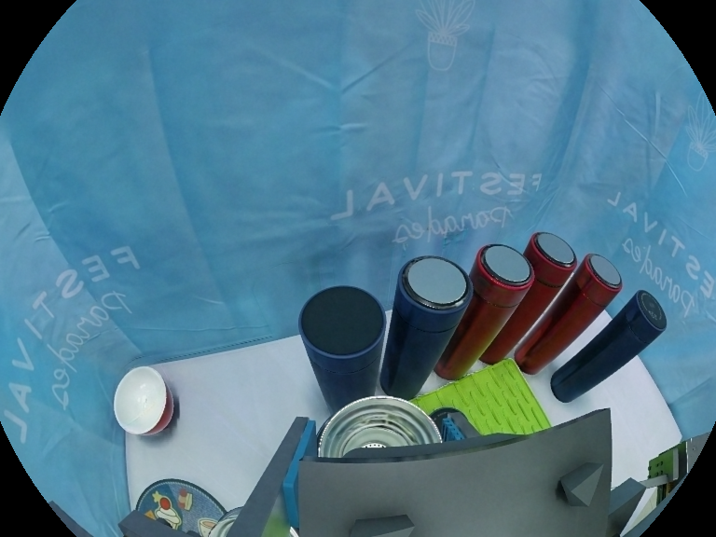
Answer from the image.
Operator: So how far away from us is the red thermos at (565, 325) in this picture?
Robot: 26.7 centimetres, roughly.
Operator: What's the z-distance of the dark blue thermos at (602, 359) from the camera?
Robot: 23.2 centimetres, roughly.
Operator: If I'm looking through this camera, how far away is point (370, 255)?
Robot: Its depth is about 37.7 centimetres.
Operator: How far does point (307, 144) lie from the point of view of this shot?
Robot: I'd say 23.6 centimetres.
